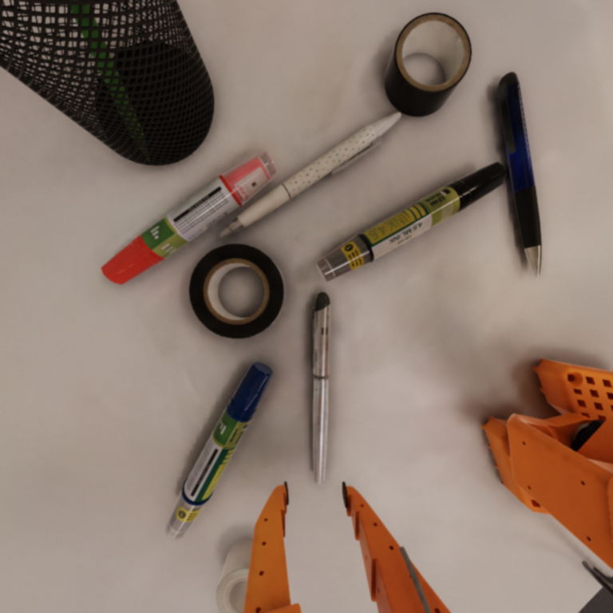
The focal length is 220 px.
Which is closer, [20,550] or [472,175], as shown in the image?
[472,175]

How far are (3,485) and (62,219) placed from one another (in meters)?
0.206

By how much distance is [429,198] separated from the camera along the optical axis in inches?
5.36

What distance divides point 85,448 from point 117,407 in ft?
0.132

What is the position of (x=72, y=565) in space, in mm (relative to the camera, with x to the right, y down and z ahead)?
(-180, 199, 167)

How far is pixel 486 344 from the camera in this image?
0.516 feet

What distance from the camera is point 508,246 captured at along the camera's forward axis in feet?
0.505

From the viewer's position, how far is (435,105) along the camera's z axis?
0.468ft

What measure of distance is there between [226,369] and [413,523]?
0.597 feet

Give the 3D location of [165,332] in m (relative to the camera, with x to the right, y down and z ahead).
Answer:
(-0.103, 0.019, 0.158)

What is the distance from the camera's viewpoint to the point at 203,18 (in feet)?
0.488

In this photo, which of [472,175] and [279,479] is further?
[279,479]

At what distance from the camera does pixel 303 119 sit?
15.1 centimetres

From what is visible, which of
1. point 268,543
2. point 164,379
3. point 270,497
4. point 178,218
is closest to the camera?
point 268,543

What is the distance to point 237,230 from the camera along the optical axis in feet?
0.487

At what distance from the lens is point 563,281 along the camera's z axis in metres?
0.155

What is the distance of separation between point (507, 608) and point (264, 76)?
1.416 feet
